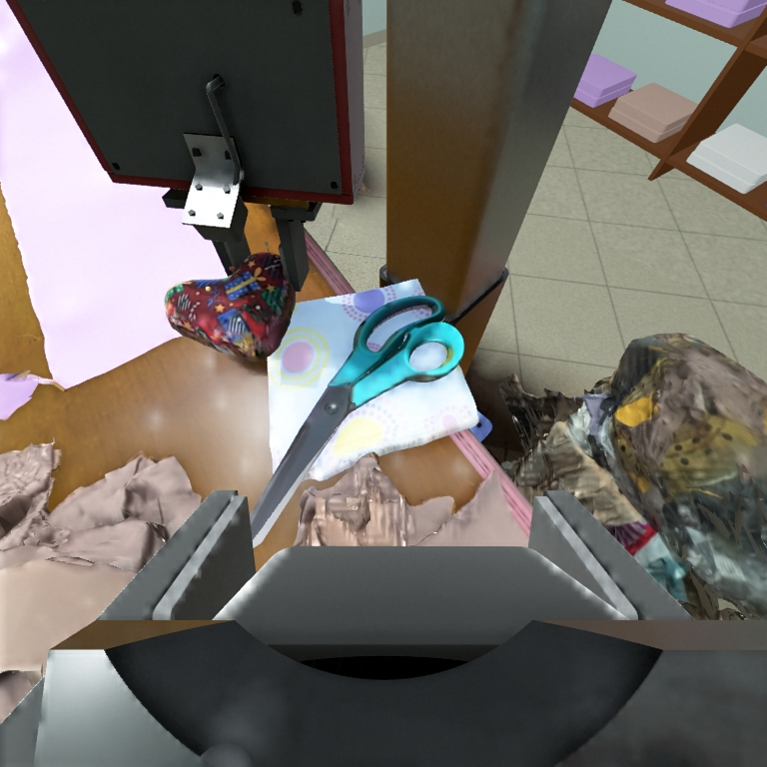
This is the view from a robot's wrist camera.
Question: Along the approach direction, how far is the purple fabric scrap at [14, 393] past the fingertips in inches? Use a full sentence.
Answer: The axial distance from the jaws to the purple fabric scrap at [14, 393] is 7.4 inches.

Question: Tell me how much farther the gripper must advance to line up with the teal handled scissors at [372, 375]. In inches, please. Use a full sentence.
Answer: The gripper's remaining advance to be level with the teal handled scissors is 6.6 inches.

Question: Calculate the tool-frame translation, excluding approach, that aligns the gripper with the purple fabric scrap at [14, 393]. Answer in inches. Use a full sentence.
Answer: To line the gripper up with the purple fabric scrap at [14, 393] in its own frame, it should move 11.8 inches to the left and 0.6 inches down.

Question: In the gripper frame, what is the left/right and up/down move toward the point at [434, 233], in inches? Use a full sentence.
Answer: The alignment correction needed for the point at [434, 233] in the tool frame is 2.5 inches to the right and 5.3 inches up.

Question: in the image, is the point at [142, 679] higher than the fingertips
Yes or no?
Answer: No.

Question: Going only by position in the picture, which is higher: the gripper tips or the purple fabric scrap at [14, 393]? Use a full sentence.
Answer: In the picture, the purple fabric scrap at [14, 393] appears higher than the gripper tips.

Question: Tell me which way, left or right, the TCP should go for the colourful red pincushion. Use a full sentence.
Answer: From the hand's current position, the colourful red pincushion is to the left.

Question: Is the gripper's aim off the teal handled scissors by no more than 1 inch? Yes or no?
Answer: Yes.

